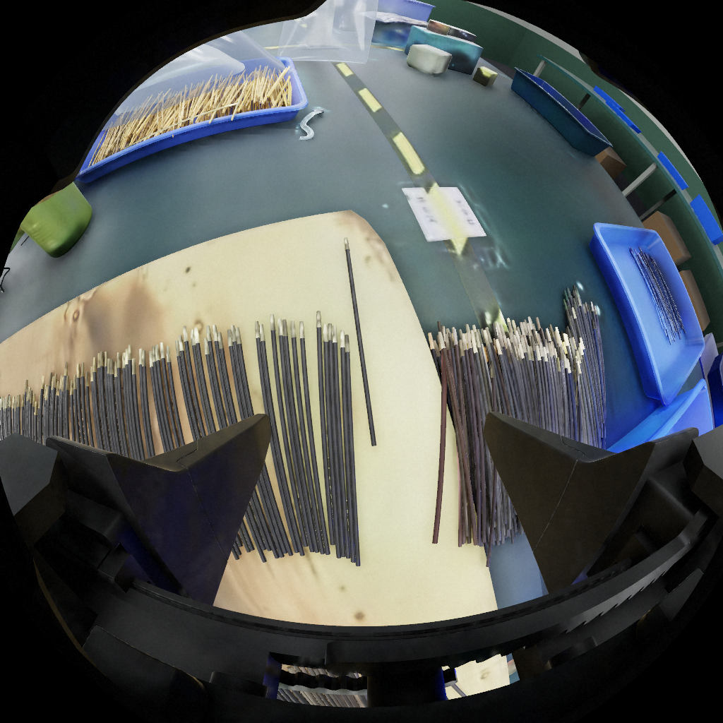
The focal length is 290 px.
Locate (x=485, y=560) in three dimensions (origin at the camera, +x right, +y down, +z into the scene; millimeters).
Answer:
(80, 128, 143)

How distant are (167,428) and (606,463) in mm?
190

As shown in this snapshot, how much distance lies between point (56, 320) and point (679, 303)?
81.8 centimetres

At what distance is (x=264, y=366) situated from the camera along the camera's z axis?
153 mm

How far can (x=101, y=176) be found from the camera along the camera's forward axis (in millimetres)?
183

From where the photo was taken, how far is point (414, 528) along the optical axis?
0.144m

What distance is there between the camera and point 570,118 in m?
0.315

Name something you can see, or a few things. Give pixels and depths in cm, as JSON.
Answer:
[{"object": "thin dark stick", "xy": [351, 281], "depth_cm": 17.2}, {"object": "light tan wooden board", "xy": [154, 301], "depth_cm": 15.5}, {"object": "blue tray", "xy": [644, 332], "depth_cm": 20.0}, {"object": "thin dark sticks", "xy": [449, 376], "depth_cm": 16.2}]

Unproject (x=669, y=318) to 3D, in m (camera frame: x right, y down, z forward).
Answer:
(0.477, -0.066, 0.259)

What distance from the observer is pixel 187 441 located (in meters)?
0.139

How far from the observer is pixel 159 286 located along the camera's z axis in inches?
6.22

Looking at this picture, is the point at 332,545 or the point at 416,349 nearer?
the point at 332,545

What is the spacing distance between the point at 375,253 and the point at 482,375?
0.347 ft

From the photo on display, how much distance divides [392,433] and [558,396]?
0.125 meters

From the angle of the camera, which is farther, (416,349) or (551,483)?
(416,349)

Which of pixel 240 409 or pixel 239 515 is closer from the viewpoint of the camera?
pixel 239 515

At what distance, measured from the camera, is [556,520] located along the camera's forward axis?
0.060m

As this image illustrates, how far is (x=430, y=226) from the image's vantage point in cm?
21.4
